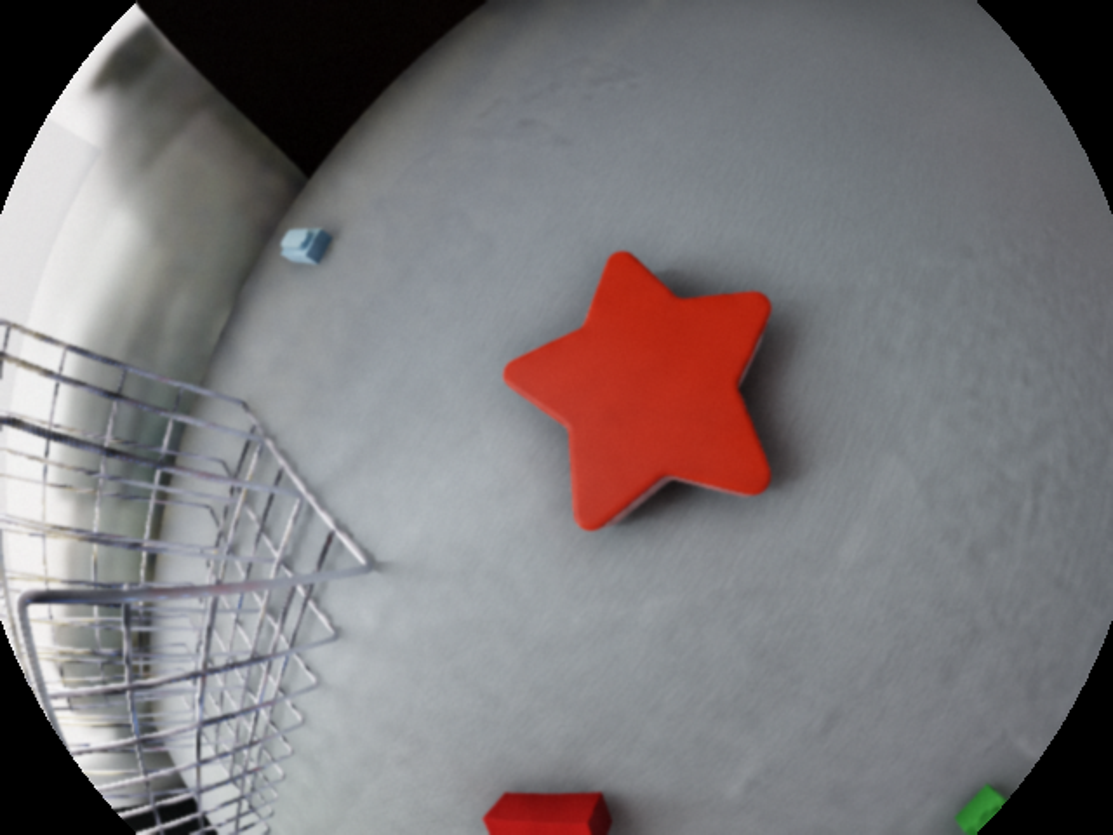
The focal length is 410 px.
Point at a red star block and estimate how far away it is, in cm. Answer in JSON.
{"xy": [693, 421], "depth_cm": 7.5}
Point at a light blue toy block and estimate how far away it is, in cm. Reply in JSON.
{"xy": [312, 249], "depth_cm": 15.3}
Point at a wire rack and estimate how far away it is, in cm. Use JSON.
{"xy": [136, 594], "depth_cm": 4.1}
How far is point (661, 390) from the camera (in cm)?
7.9
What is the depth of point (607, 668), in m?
0.09
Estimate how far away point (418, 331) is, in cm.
12.6
